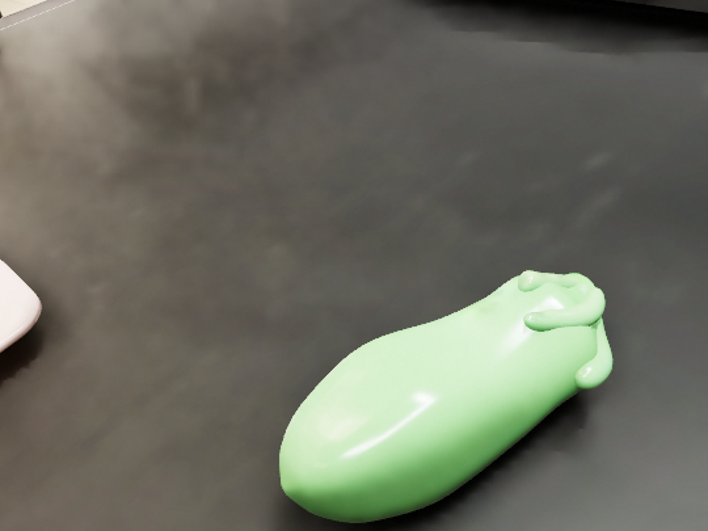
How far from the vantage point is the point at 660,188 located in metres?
0.22

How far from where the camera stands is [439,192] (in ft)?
0.79

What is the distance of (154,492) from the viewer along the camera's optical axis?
163 millimetres

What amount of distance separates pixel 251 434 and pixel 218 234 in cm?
8.7

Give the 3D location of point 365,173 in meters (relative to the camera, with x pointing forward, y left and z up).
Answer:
(0.256, -0.004, 0.032)

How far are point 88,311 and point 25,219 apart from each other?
0.07 meters

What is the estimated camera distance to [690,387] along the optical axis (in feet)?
0.53

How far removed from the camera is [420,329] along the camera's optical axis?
0.491 feet

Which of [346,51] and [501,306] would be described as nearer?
[501,306]

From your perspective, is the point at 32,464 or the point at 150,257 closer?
the point at 32,464

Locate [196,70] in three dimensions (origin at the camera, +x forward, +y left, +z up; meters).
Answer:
(0.352, 0.075, 0.093)

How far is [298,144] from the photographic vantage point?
279 millimetres

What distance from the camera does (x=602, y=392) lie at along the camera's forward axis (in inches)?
6.50

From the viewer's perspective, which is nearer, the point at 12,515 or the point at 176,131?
the point at 12,515

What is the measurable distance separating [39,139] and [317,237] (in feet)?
0.52

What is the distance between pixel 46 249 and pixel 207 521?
0.13 metres

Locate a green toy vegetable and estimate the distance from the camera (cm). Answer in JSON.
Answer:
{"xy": [467, 370], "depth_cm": 13.9}

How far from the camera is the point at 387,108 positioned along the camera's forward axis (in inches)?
11.49
